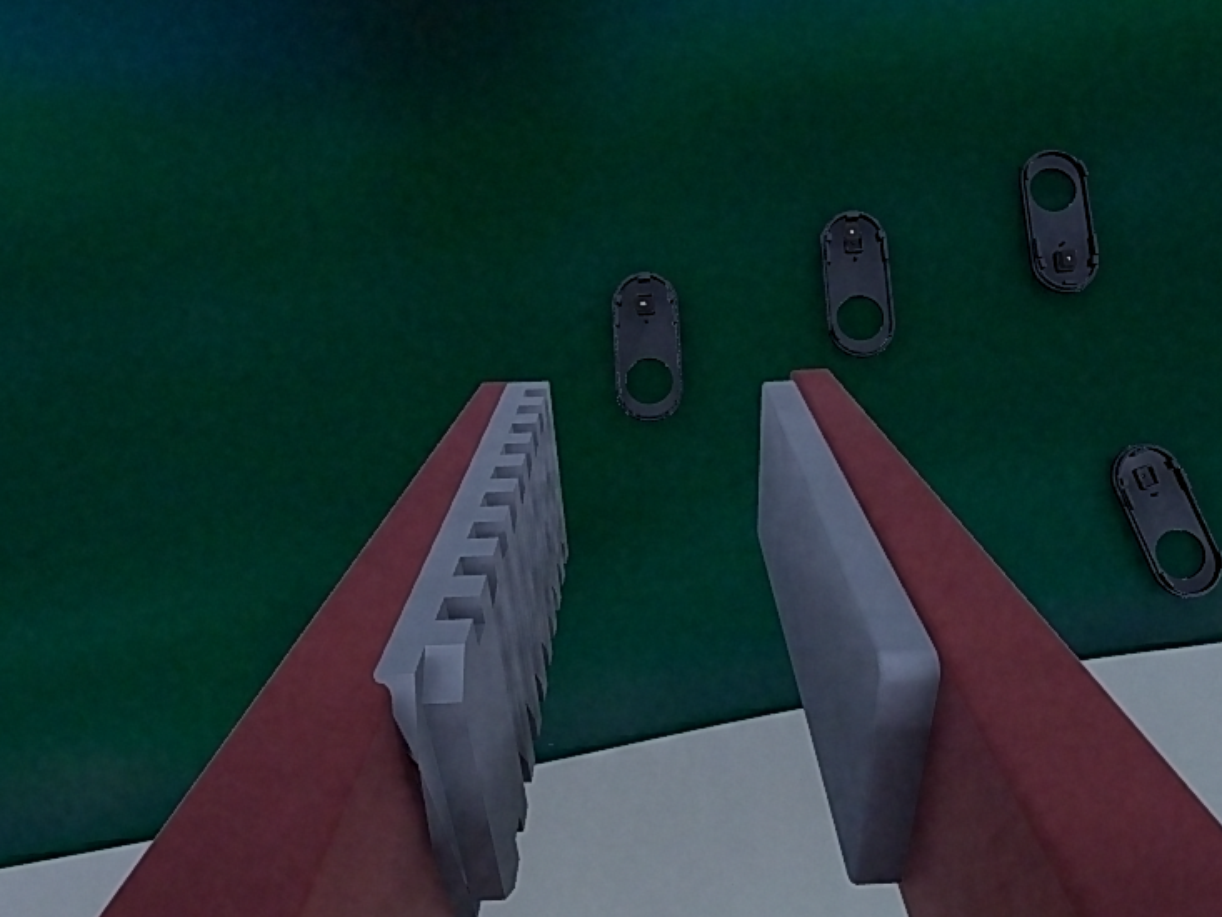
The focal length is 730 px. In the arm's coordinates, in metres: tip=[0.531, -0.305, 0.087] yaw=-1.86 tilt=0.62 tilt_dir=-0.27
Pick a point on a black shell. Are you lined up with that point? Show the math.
Black shell: pixel (661, 344)
Where the gripper would land if lowered straight down: (663, 518)
Offset right in the picture ≈ 0.002 m
Offset up in the picture ≈ 0.037 m
Picture right, in the arm's axes = (cos(yaw), sin(yaw)) = (cos(-1.86), sin(-1.86)) = (-0.285, -0.958)
Picture up, in the arm's axes = (-sin(yaw), cos(yaw)) = (0.958, -0.285)
Move = offset right * picture right + offset up * picture up = 0.002 * (-0.285, -0.958) + 0.037 * (0.958, -0.285) = (0.035, -0.012) m
Goal = tip + move = (0.531, -0.305) + (0.035, -0.012) = (0.566, -0.317) m
Distance to move = sqrt(0.035^2 + (-0.012)^2) = 0.037 m
Lined up (within 0.02 m)? 0.037 >= 0.02, so no
